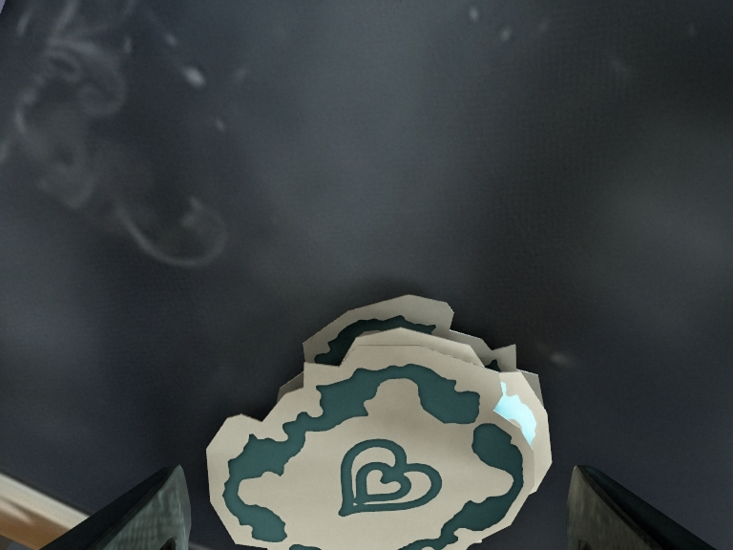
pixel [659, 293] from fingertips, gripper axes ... Right: 54mm, up: 35mm, forward: 15mm.
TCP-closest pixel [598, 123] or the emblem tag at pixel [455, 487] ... The emblem tag at pixel [455, 487].
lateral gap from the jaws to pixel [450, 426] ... Right: 15mm.
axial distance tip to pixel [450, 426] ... 7mm.
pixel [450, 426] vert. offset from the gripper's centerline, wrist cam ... Up: 10mm.
